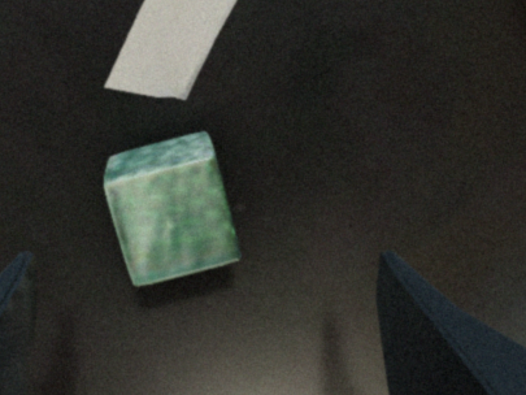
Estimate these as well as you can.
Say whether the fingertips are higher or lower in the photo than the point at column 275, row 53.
The fingertips are lower in the photo.
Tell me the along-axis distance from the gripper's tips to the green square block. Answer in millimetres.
The along-axis distance from the fingertips to the green square block works out to 31 mm.
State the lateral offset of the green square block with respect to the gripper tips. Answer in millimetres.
The left-right offset of the green square block with respect to the end effector is 11 mm to the left.
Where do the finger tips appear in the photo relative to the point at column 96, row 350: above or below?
The finger tips appear above the point at column 96, row 350 in the photo.
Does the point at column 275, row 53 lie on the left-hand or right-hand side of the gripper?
The point at column 275, row 53 is positioned to the gripper's right.
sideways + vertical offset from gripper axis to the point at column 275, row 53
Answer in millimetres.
To center the point at column 275, row 53 on the tool axis, the gripper moves 21 mm to the right and 39 mm up.
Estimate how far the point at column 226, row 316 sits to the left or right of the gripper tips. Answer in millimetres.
The left-right offset of the point at column 226, row 316 with respect to the end effector is 9 mm to the right.
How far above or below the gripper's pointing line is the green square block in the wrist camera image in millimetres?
In the end effector frame, the vertical misalignment between the approach axis and the green square block is 5 mm up.
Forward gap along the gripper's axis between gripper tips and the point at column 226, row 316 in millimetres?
Measured along the approach axis, the fingertips are short of the point at column 226, row 316 by 60 mm.
